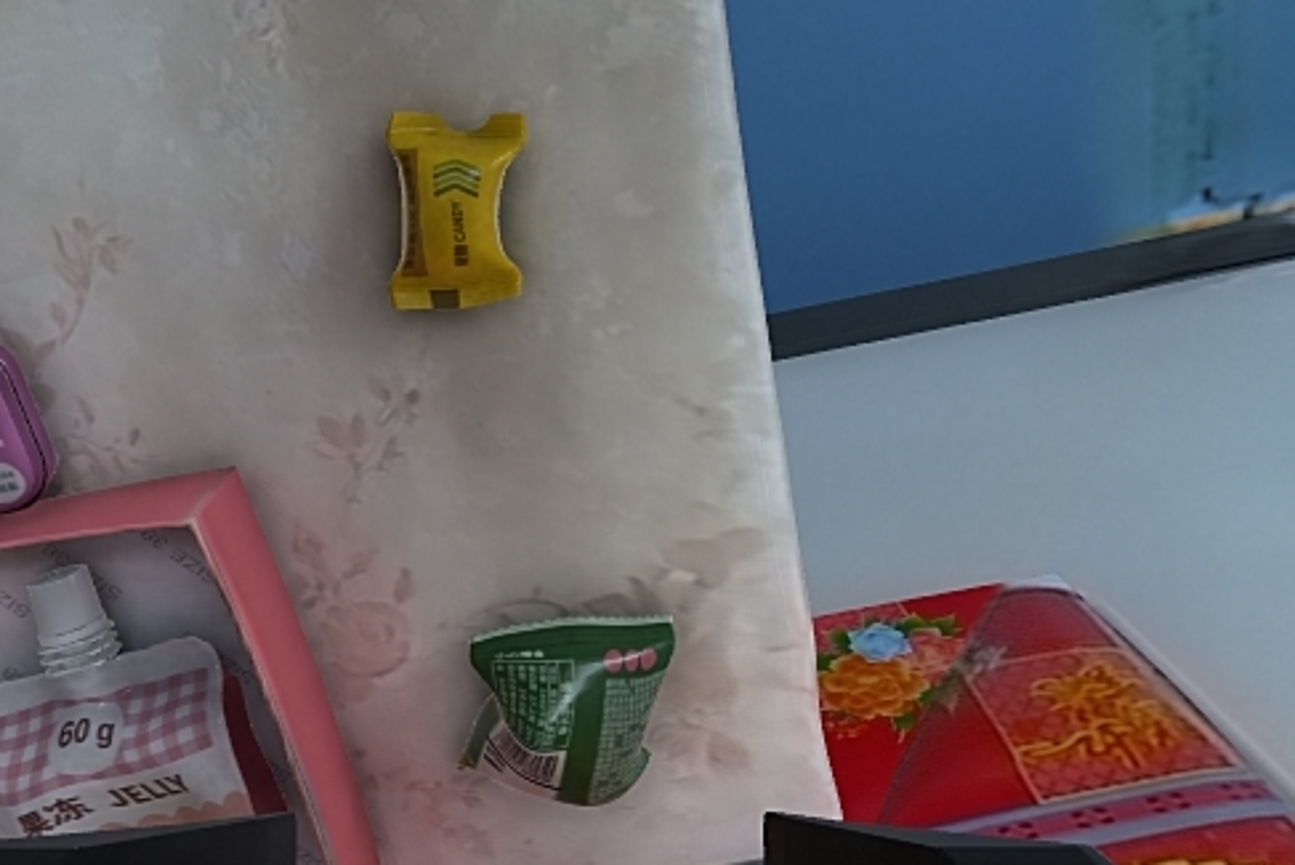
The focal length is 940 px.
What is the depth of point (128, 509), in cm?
23.4
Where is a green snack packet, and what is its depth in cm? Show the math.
Location: (591, 735)
Edges: (555, 801), (574, 617)
Apparent size = √((574 - 555)² + (801 - 617)²) = 185 px
Actual size ≈ 5.2 cm
Depth = focal length · actual size / apparent size = 940 · 5.2 / 185 = 26.4 cm
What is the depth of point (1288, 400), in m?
0.534
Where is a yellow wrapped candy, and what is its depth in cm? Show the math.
Location: (477, 270)
Edges: (456, 131), (456, 308)
Apparent size = 308 - 131 = 177 px
Actual size ≈ 4.3 cm
Depth = focal length · actual size / apparent size = 940 · 4.3 / 177 = 22.8 cm
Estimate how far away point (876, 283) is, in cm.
83.9
